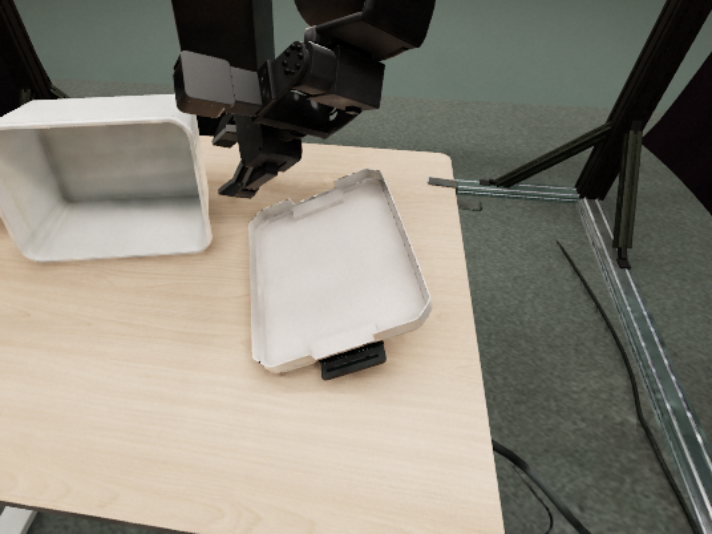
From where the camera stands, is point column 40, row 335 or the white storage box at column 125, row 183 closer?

point column 40, row 335

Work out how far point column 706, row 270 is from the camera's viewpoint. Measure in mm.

1530 millimetres

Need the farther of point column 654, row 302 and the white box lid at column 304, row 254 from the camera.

point column 654, row 302

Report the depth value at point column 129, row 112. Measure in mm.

481 millimetres

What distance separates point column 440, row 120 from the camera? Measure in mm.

2128 millimetres

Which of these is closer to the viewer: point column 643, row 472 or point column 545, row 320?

point column 643, row 472

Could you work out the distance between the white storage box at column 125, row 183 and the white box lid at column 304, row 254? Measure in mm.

294 millimetres

